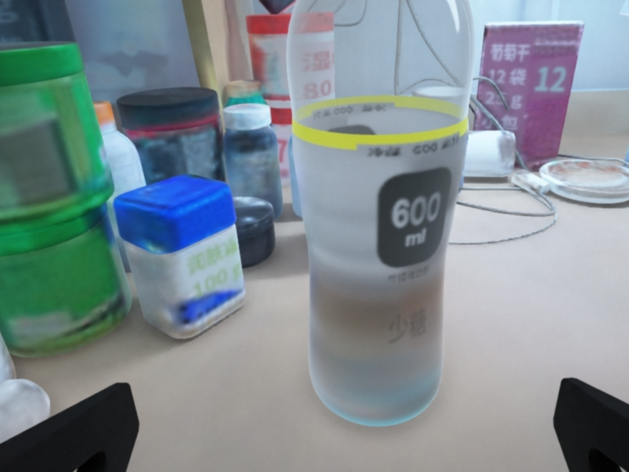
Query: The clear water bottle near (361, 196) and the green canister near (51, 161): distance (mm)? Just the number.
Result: 180
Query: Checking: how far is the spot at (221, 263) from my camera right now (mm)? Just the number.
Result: 297
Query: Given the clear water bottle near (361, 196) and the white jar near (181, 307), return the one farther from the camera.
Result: white jar
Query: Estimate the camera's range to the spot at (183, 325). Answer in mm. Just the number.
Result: 289
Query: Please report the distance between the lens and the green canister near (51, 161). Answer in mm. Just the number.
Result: 248
